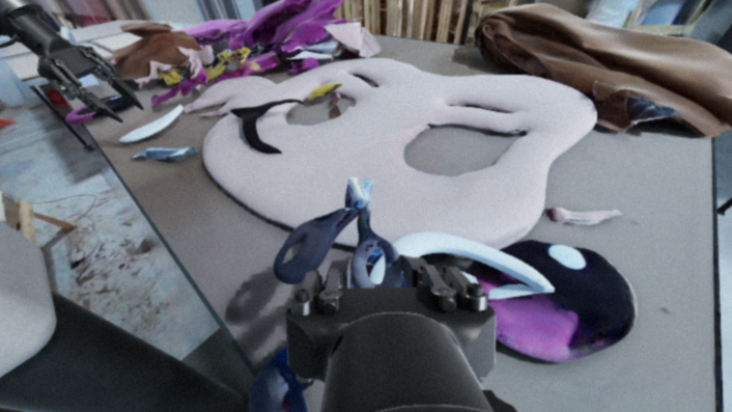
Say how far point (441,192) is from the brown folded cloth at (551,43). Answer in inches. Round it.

26 in.

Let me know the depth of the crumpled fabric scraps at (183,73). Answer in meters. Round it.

0.92 m.

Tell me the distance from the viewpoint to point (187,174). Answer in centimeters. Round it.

52 cm.

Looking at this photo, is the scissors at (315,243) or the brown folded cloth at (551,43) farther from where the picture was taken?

The brown folded cloth.

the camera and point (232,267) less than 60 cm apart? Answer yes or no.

Yes.

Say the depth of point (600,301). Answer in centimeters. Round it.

29 cm.

